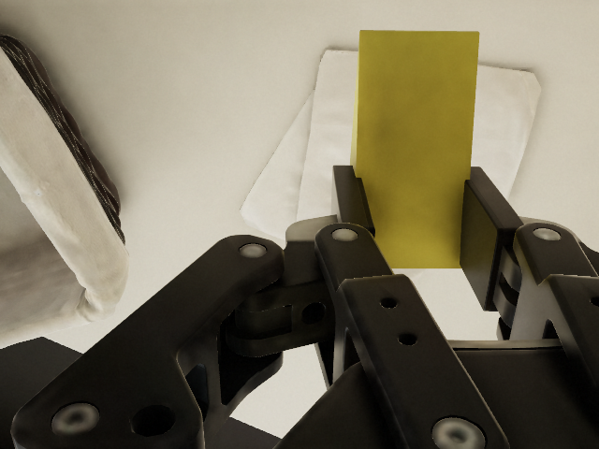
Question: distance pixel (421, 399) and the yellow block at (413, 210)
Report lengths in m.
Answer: 0.086 m

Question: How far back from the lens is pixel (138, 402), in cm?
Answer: 8.1 cm

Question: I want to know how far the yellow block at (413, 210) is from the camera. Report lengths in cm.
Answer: 15.6 cm

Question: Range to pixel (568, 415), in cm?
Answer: 8.3 cm

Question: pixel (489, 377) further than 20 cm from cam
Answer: no

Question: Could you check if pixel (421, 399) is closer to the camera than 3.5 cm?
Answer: no

